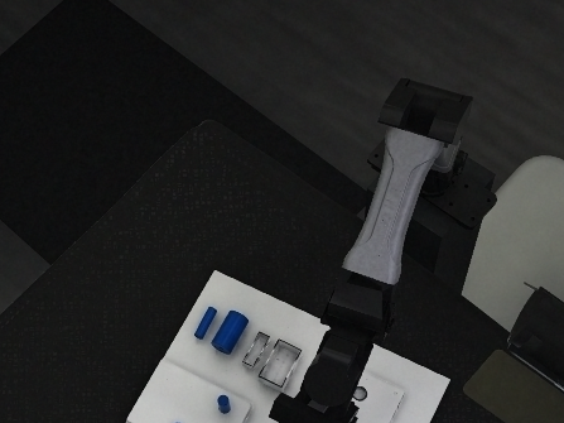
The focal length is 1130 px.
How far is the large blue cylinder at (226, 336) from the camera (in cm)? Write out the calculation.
Actual size: about 6.4 cm
Endpoints: (219, 350), (240, 313)
Size in the image = sqrt((240 - 219)^2 + (350 - 313)^2) = 43 px
Distance = focal length * actual size / size in the image = 1130 * 6.4 / 43 = 168.2 cm
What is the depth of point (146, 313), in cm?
172.9
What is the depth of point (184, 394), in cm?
164.3
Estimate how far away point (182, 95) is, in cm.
278.2
